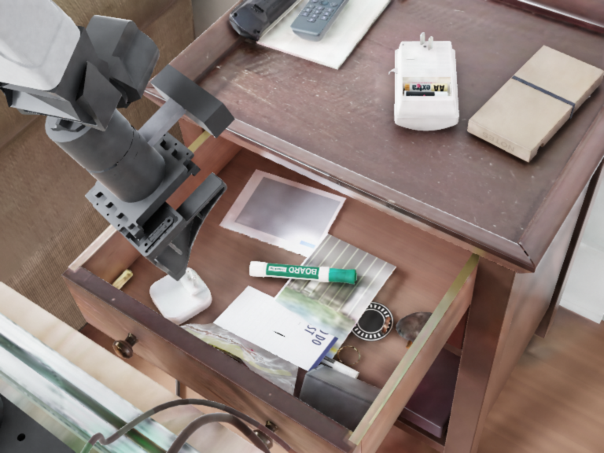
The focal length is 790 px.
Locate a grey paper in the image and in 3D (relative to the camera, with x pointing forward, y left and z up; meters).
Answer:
(275,200), at (1.000, 0.033, 0.032)

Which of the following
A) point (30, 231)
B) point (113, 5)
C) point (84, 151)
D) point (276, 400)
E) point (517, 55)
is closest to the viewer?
point (84, 151)

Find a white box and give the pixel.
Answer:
(426,112)

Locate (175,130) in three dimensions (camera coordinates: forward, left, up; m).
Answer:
(1.499, 0.239, 0.182)

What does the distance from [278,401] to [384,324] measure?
174mm

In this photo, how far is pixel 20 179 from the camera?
1206 mm

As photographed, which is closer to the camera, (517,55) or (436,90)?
(436,90)

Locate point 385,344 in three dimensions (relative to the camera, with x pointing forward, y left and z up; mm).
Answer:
(870, -92, -129)

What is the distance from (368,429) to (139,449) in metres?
0.233

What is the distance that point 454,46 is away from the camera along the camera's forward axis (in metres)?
1.002

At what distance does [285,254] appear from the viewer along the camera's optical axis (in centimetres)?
95.2

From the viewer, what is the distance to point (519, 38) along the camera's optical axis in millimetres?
1003

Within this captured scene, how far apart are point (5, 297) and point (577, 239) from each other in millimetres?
863

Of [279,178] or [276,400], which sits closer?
[276,400]

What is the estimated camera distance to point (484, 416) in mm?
1141

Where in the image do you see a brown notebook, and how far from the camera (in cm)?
[528,119], 88.3 cm

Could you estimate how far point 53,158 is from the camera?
124.9 centimetres

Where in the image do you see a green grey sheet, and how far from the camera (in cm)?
(325, 306), 89.5 cm

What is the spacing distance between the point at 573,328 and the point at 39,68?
121.3 centimetres

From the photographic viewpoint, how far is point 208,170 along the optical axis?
1.014 m

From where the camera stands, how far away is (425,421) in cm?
123.8
